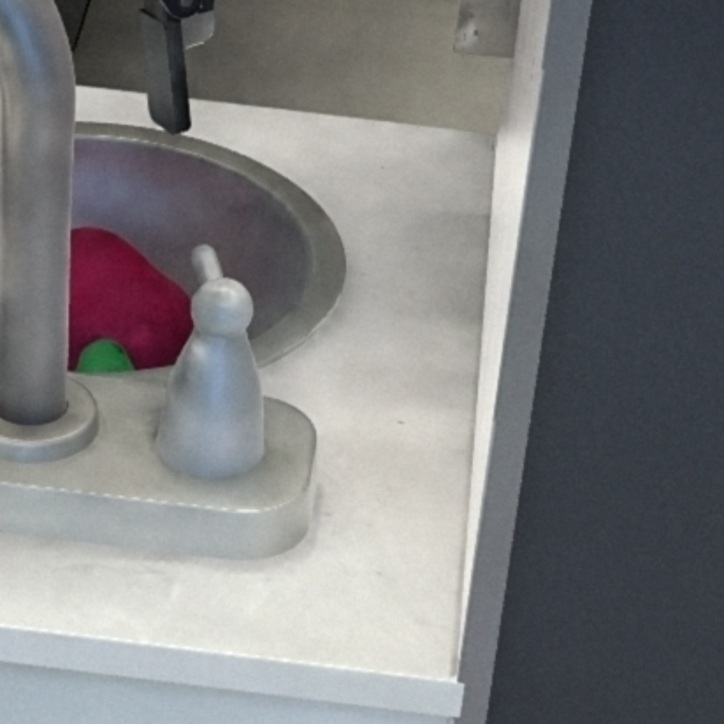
1. Which is the more distant of the spot at (566, 118) and the faucet handle at (224, 438)? Reply in plain English.
The faucet handle at (224, 438), I'd say.
2. Quick one: depth of the spot at (707, 424)? Roughly is fine. Reply in plain English.
About 65 cm from the camera.
3. what's the real distance the faucet handle at (224, 438) to the spot at (707, 424)
Roughly is fine. Reply in plain English.
Somewhere around 14 cm.
4. Relative to the camera, is the spot at (412, 308) nearer than the spot at (577, 39)? Answer yes or no.
No.
5. the camera and the spot at (215, 211) less than 40 cm apart? Answer yes or no.
No.
6. Report the depth value at the spot at (27, 232). Roughly is fine. Reply in plain English.
It's about 69 cm away.
7. please estimate depth for the spot at (125, 508)
Roughly is fine. Reply in plain English.
It's roughly 71 cm from the lens.
